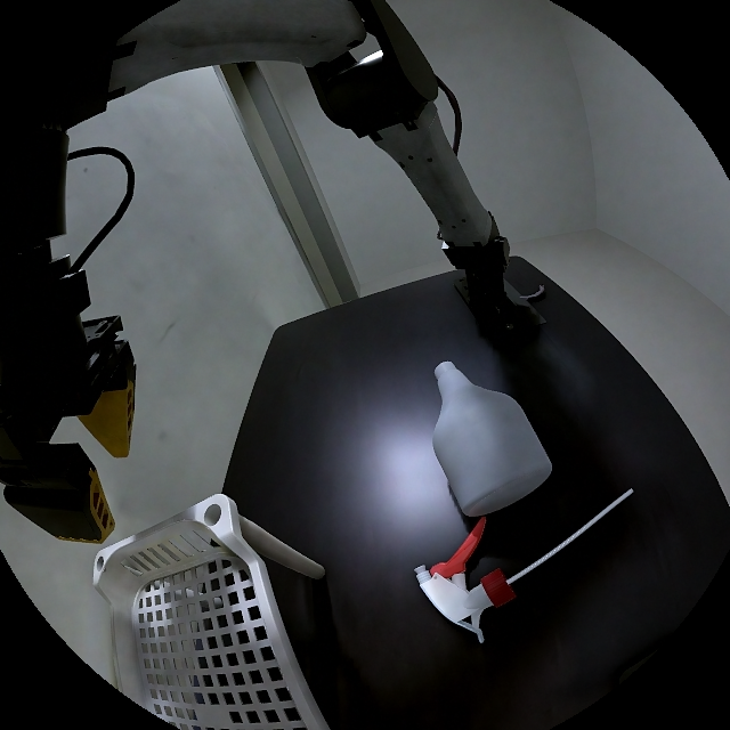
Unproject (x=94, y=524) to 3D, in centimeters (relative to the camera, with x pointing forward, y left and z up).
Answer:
(7.0, 12.3, -7.2)

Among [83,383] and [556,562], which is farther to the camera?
[556,562]

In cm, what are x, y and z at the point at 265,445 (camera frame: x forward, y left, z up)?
(37.7, 14.4, -11.6)

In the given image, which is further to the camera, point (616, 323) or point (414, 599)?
point (616, 323)

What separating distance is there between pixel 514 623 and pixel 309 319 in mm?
624

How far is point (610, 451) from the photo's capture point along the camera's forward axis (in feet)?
0.658

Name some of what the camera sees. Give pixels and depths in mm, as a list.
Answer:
- white bottle (497, 476): 168 mm
- white plastic rack (228, 535): 121 mm

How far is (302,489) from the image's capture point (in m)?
0.304

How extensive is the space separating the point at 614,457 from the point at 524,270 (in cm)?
41.5

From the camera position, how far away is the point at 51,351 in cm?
6.4

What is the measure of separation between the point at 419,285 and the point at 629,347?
4.291ft

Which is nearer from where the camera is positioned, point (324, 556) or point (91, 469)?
point (91, 469)

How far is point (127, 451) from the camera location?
0.145 meters

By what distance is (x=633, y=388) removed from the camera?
23.0 cm

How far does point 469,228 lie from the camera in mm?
298

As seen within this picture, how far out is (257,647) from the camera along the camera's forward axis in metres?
0.094

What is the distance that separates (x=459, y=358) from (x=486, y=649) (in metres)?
0.345

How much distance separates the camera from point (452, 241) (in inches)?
13.21
